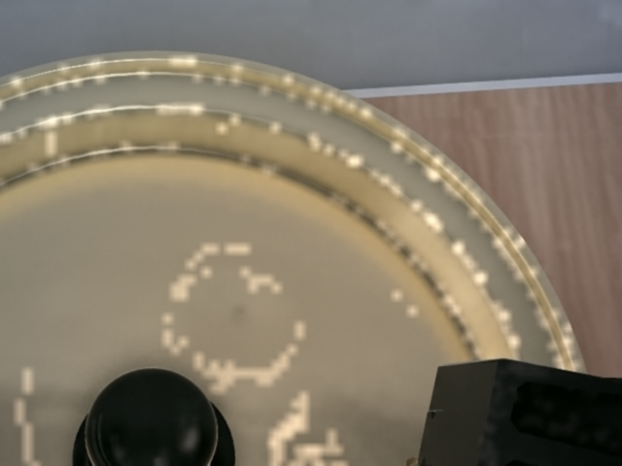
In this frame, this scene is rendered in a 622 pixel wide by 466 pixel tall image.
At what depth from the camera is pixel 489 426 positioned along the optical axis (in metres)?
0.217

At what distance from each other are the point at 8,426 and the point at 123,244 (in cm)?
4.1

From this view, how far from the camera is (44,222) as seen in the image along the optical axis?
1.148 ft

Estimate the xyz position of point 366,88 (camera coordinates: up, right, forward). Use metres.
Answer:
(0.036, 0.014, 0.451)

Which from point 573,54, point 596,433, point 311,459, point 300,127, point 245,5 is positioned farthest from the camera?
point 573,54

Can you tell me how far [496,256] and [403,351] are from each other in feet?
0.086

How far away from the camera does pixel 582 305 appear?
0.435 meters

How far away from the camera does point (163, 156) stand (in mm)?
361

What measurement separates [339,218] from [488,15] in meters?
0.086

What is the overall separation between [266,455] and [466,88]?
0.151 m

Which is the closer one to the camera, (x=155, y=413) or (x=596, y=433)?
(x=596, y=433)

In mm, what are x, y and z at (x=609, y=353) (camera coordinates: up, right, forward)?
(-29, 70, 431)

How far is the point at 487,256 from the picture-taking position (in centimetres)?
35.1

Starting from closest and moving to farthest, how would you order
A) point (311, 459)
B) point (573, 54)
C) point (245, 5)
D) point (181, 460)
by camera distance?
point (181, 460), point (311, 459), point (245, 5), point (573, 54)

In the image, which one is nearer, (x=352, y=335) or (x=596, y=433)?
(x=596, y=433)

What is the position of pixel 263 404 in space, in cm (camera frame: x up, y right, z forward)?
(-3.1, -0.9, 33.4)

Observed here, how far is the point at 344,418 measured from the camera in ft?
1.102

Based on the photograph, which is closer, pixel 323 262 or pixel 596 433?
pixel 596 433

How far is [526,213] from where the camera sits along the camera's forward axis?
44.2 cm

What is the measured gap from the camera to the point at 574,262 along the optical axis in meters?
0.438

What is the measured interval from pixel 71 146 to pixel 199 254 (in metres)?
0.036

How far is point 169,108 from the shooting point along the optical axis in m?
0.358

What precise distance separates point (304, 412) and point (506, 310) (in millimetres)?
44
